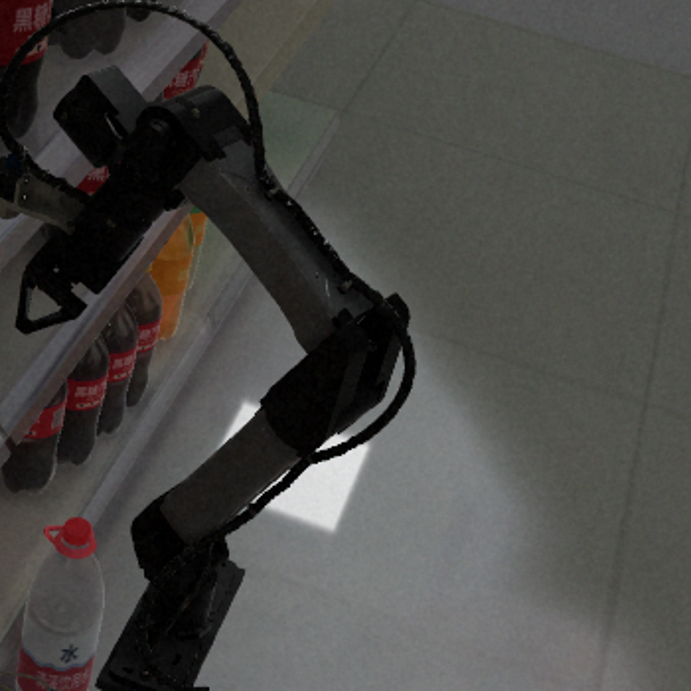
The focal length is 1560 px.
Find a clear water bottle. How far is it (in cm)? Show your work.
Location: (72, 579)
Opposite edges: (27, 601), (102, 613)
Span in the image = √((102 - 27)² + (613 - 601)²) = 76 px
Actual span ≈ 9.7 cm
Distance = focal length · actual span / span in the image = 1560 · 9.7 / 76 = 199.1 cm
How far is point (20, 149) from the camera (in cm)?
137.7
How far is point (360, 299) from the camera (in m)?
1.260
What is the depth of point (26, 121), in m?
1.616
